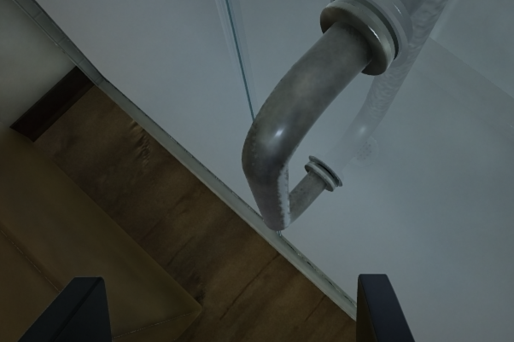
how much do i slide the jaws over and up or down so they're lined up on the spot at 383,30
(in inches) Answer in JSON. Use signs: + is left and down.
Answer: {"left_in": -1.8, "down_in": -2.8}
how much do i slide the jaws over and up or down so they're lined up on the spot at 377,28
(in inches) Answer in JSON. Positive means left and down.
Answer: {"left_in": -1.7, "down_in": -2.8}
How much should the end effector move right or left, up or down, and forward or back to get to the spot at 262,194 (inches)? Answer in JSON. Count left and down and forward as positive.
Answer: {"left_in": -0.1, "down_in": -0.1, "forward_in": 3.1}
